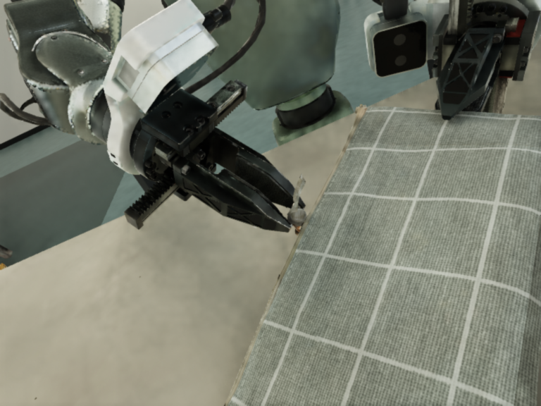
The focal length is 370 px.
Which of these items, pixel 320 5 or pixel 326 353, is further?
pixel 320 5

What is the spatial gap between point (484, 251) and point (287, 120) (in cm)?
46.6

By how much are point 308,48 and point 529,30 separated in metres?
0.29

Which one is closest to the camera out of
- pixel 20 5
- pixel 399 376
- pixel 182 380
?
pixel 399 376

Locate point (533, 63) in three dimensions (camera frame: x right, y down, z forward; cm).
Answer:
(26.3, -13.9, 37.4)

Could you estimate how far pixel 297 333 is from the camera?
176mm

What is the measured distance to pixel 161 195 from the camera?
231 mm

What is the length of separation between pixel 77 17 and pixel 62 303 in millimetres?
257

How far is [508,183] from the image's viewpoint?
17.4 cm

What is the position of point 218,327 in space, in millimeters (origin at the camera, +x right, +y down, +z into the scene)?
(-36, 85, 257)

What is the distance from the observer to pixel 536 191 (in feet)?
0.55

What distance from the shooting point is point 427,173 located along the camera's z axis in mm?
200

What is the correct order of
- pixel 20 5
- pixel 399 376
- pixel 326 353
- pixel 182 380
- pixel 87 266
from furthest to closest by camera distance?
pixel 87 266
pixel 20 5
pixel 182 380
pixel 326 353
pixel 399 376

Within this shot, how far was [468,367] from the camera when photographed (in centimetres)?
13.2

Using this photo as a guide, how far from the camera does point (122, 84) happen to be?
0.19m

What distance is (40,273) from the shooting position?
0.43 metres

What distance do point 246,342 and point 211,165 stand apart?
11.7cm

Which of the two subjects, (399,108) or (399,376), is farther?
(399,108)

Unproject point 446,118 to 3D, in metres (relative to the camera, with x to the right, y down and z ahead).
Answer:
(0.106, -0.051, 0.225)

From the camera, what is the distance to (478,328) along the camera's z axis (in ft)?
0.45

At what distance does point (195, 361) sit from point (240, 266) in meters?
0.08

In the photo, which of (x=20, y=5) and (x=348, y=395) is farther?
(x=20, y=5)

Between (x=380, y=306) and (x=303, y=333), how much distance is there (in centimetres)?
3.7
